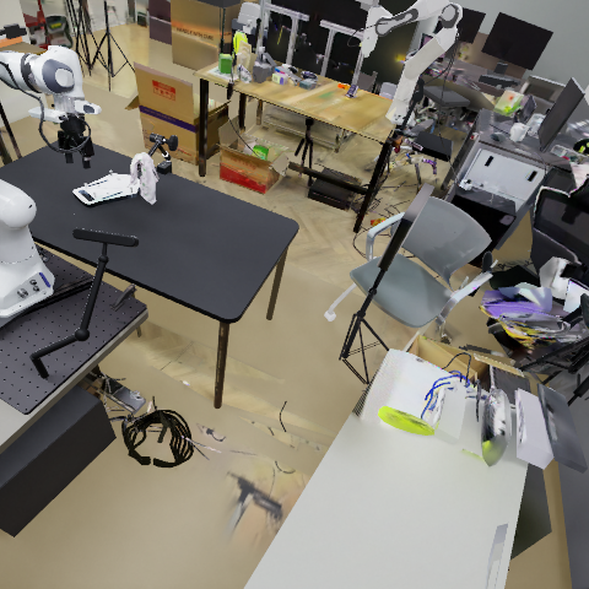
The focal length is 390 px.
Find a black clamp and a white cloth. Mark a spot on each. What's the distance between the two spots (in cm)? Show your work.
Black clamp: at (162, 166), depth ≈ 189.1 cm
White cloth: at (149, 166), depth ≈ 155.8 cm
Gap in the image plane ≈ 12.5 cm
Depth gap = 189.1 − 155.8 = 33.3 cm
Total distance = √(gap in the image plane² + depth gap²) = √(12.5² + 33.3²) = 35.6 cm
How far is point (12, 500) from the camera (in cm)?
130.9
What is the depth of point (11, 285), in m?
1.17
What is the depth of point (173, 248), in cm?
157.0
